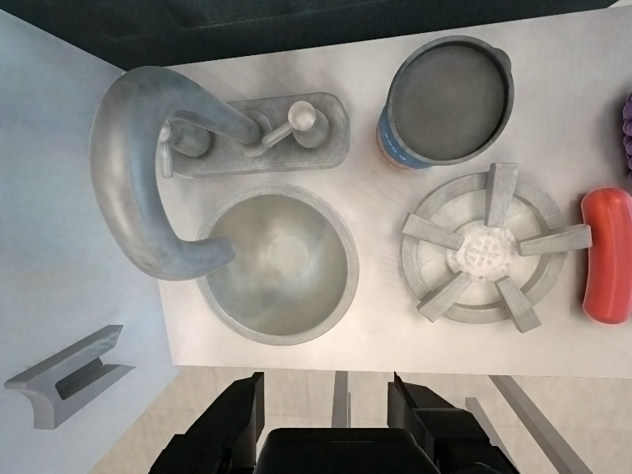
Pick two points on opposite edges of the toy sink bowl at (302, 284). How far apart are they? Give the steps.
Physical span ≈ 16.0 cm
Edge pixels: (277, 182), (277, 345)
Apparent span = 345 − 182 = 163 px
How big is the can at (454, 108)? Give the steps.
Physical span ≈ 6.5 cm
Edge pixels: (390, 86), (505, 126)
Apparent span = √((505 − 390)² + (126 − 86)²) = 122 px
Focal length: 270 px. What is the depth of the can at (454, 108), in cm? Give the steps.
Distance = focal length × physical span ÷ apparent span = 270 × 6.5 ÷ 122 = 14.4 cm
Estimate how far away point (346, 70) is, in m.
0.219
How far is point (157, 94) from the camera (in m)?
0.100
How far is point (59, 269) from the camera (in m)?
0.185
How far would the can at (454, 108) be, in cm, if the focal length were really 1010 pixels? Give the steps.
Distance = focal length × physical span ÷ apparent span = 1010 × 6.5 ÷ 122 = 53.8 cm
